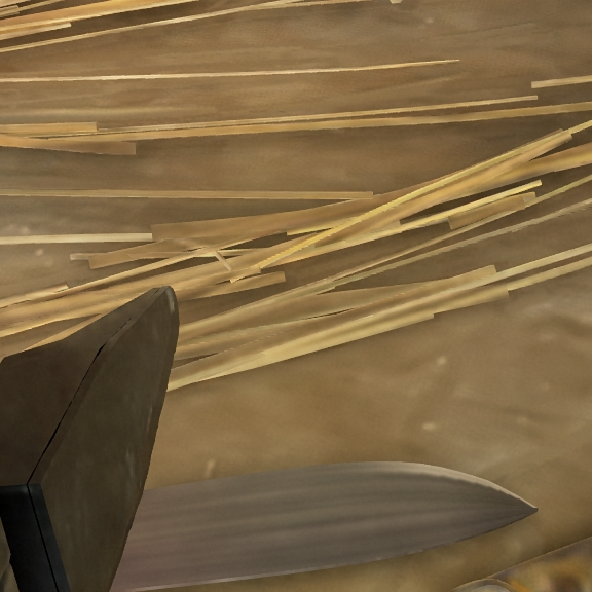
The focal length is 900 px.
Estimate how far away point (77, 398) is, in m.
0.093
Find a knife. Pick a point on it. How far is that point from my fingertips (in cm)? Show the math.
Where the fingertips would meet: pixel (408, 275), depth ≈ 14.0 cm
Knife: pixel (350, 506), depth ≈ 22.3 cm
Ahead = object depth - fingertip depth = 22.3 - 14.0 = 8.3 cm
Right of the fingertips ≈ -0.9 cm
Down from the fingertips ≈ 5.5 cm
Straight-line distance = sqrt(ahead^2 + right^2 + down^2) = sqrt(8.3^2 + (-0.9)^2 + 5.5^2) = 10.0 cm
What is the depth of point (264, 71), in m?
0.300
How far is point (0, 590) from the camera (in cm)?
7.5
